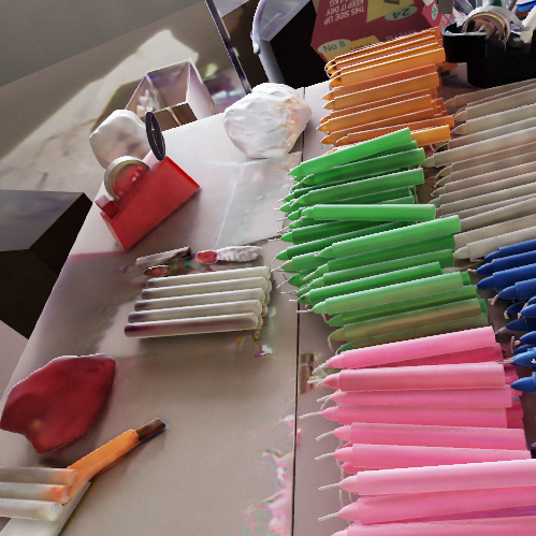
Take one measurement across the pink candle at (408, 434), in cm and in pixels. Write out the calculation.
True size ≈ 20.4 cm
Edge pixels: (328, 432), (525, 439)
Size in pixels = √((525 − 328)² + (439 − 432)²) = 197 px
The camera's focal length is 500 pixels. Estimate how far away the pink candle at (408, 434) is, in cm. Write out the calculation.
Depth = focal length × true size / size in pixels = 500 × 20.4 / 197 = 51.8 cm
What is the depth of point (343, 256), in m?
0.710
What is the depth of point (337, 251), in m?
0.706
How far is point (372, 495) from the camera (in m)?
0.536
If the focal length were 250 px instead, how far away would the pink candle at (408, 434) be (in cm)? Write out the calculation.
Depth = focal length × true size / size in pixels = 250 × 20.4 / 197 = 25.9 cm
